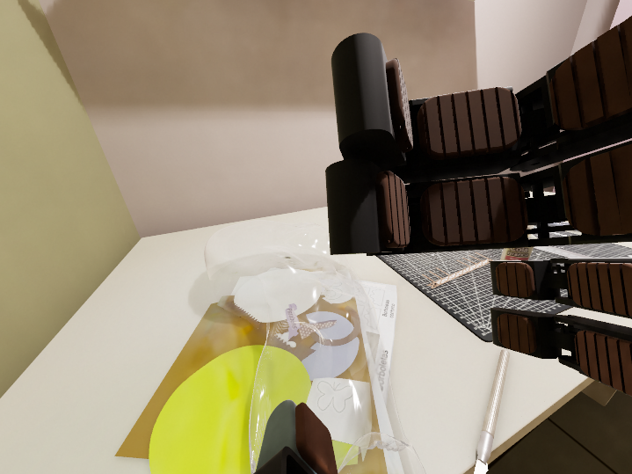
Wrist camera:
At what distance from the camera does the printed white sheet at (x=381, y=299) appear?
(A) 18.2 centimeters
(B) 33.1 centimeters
(B)
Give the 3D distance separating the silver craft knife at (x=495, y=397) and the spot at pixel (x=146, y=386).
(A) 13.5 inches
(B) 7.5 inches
(A)
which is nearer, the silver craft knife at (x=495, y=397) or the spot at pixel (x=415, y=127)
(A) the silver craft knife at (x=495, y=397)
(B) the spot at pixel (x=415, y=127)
(B)
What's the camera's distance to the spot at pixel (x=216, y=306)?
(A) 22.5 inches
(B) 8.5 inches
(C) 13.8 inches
(C)
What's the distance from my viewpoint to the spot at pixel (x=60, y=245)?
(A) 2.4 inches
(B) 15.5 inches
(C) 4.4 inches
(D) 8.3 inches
(B)
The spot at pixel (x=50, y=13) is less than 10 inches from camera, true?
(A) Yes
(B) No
(B)
